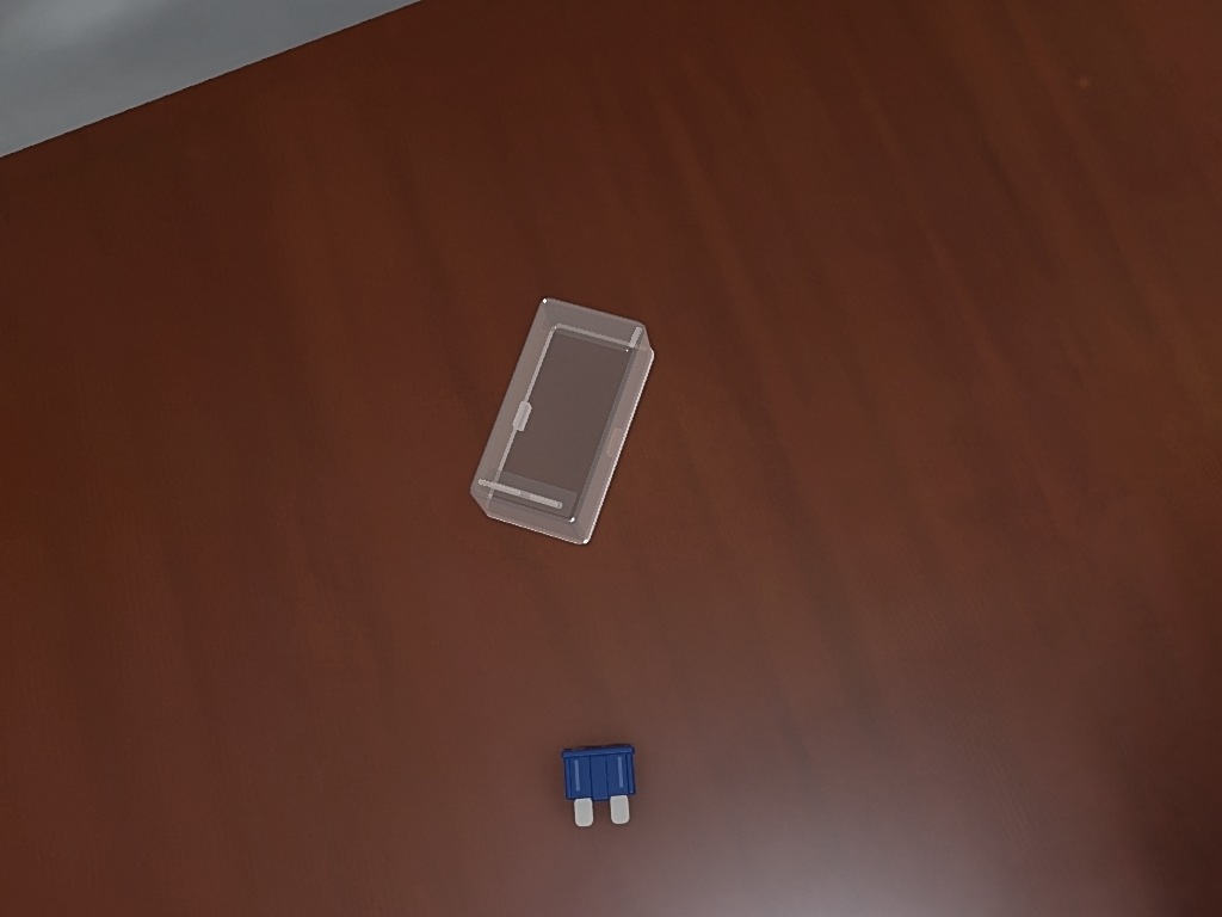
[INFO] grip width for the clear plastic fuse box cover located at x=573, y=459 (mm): 37
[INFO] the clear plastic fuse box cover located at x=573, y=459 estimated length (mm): 64
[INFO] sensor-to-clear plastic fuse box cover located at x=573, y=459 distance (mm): 369
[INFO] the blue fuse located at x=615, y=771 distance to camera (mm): 359
